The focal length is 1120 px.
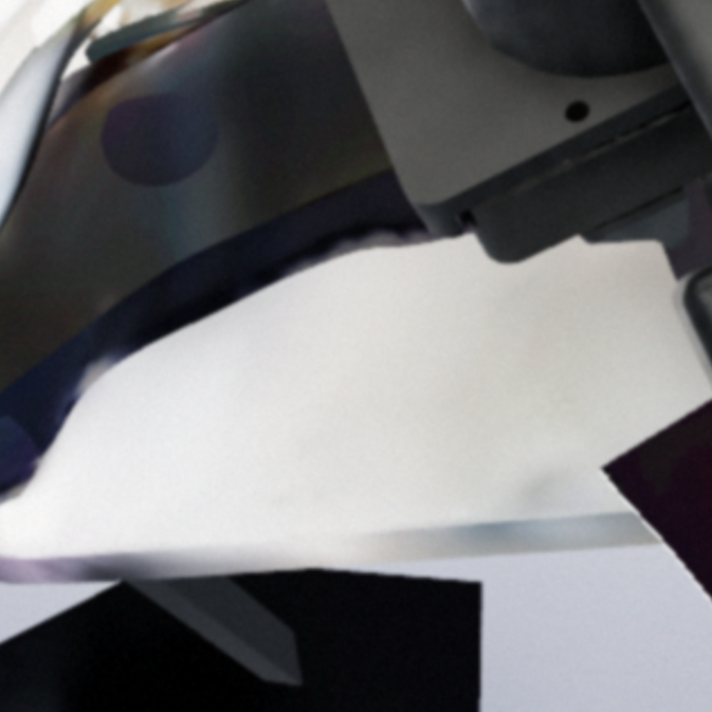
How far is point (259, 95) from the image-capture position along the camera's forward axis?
1.471 feet

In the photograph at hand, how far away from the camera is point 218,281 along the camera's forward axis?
43.4 centimetres

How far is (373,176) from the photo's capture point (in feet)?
1.385

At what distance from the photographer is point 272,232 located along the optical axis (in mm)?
432

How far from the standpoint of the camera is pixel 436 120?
0.200m

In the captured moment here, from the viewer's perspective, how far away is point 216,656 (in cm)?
105.5

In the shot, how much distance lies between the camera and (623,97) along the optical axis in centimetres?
18.8
